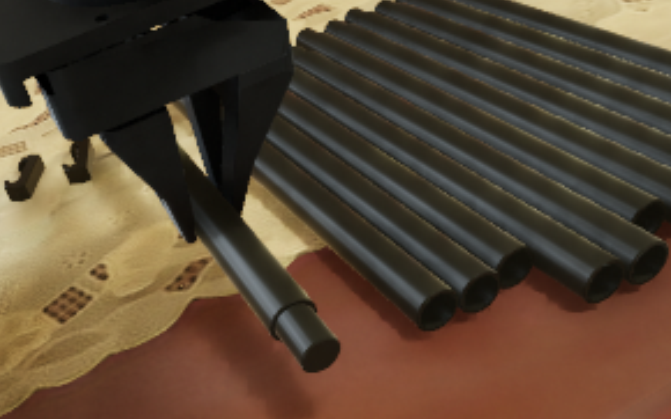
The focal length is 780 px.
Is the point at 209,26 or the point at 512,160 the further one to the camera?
the point at 512,160

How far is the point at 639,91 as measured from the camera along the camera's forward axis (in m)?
0.35

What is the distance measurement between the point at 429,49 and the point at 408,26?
3.1cm

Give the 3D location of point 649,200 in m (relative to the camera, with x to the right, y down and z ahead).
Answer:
(0.105, -0.002, 0.285)

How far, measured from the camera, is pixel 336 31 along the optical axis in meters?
0.47

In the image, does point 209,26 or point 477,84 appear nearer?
point 209,26

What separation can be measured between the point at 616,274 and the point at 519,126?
3.76 inches

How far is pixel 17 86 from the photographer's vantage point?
196 millimetres

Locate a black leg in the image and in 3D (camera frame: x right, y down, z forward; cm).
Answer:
(295, 306), at (-1.2, 2.9, 23.6)

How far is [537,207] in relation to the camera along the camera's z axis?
299mm

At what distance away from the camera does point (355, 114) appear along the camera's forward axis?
372 mm

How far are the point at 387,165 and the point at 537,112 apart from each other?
67 mm

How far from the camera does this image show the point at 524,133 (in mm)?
335

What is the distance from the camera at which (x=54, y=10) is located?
0.21m

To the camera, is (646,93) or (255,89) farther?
(646,93)

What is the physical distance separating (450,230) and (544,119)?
7.8 centimetres

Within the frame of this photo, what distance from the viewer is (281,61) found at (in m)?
0.23

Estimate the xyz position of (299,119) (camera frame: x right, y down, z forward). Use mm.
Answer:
(-18, -42, 381)
